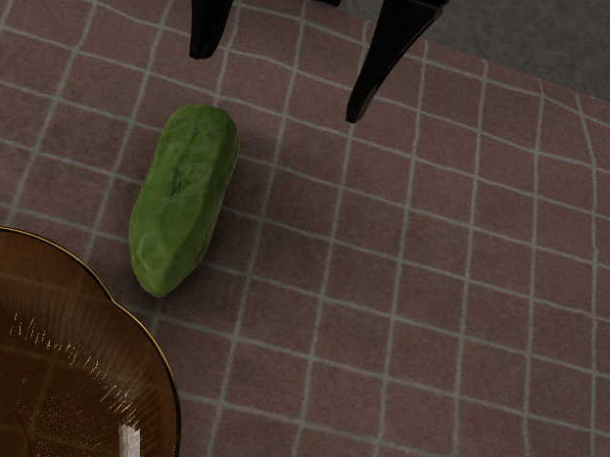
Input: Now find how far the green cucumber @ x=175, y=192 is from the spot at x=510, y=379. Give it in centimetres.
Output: Approx. 24.2 cm.
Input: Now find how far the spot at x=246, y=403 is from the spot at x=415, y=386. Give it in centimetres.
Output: Approx. 10.6 cm.
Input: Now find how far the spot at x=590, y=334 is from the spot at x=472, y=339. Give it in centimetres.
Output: Approx. 8.9 cm.
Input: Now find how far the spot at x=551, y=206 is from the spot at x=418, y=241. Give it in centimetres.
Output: Approx. 11.2 cm.
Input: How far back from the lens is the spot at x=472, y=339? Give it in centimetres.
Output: Approx. 53.5 cm.
